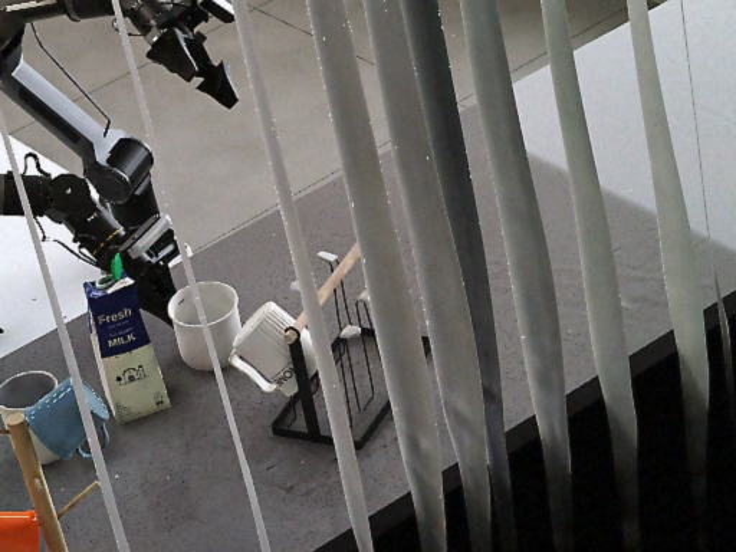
[INFO] the white ribbed mug at pixel (269, 351) depth beyond the spot at pixel (364, 128): 0.38 m.
[INFO] the spot at pixel (13, 371) depth beyond the wooden mug tree at pixel (51, 534): 0.51 m.
[INFO] depth of the black wire cup rack at pixel (291, 335): 2.75 m.
[INFO] the spot at pixel (679, 138) z distance from camera: 3.30 m.
[INFO] viewer distance to the spot at pixel (390, 380): 2.64 m.
[INFO] direct distance the wooden mug tree at pixel (51, 534)–the spot at pixel (506, 206): 0.65 m.
